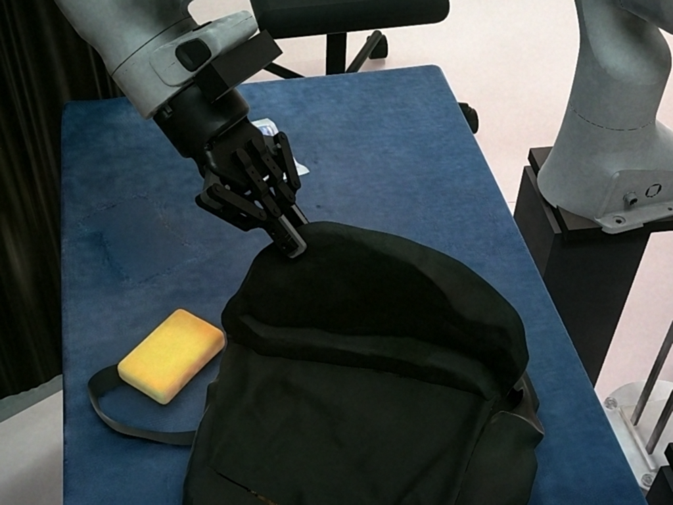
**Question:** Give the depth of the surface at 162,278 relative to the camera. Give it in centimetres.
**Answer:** 118.7 centimeters

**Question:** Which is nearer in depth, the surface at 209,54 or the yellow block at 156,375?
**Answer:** the surface at 209,54

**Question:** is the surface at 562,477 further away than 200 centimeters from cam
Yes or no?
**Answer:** no

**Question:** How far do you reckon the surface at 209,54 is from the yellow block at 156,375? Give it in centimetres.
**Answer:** 41.7 centimeters

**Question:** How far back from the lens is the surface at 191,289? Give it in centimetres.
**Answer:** 117.5 centimeters

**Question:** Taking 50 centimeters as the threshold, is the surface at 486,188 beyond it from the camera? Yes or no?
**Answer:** yes

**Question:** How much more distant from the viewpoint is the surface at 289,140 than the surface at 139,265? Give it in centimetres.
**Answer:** 18.6 centimeters

